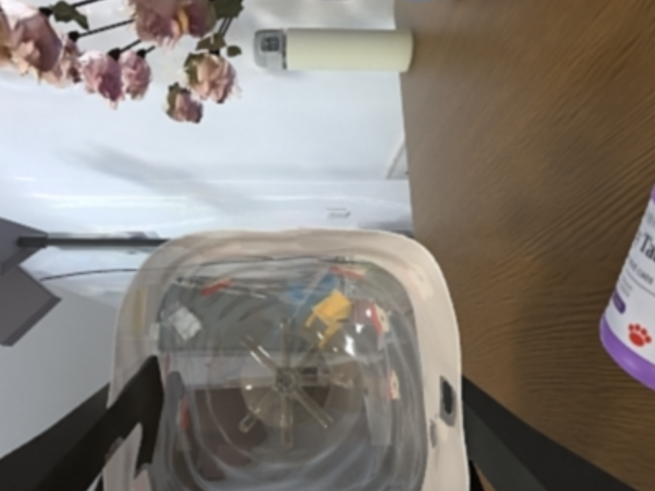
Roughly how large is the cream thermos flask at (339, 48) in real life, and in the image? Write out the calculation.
Physical size ≈ 18.9 cm
Opposite edges: (287, 48), (411, 50)
Size in the image = sqrt((411 - 287)^2 + (50 - 48)^2) = 124 px
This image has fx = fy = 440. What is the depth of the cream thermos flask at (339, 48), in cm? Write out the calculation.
Depth = focal length * physical size / size in the image = 440 * 18.9 / 124 = 67.1 cm
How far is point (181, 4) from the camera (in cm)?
58.0
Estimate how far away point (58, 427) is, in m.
0.070
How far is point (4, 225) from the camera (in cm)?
112.2
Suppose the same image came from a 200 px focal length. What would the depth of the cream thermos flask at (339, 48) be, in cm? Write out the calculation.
Depth = focal length * physical size / size in the image = 200 * 18.9 / 124 = 30.5 cm
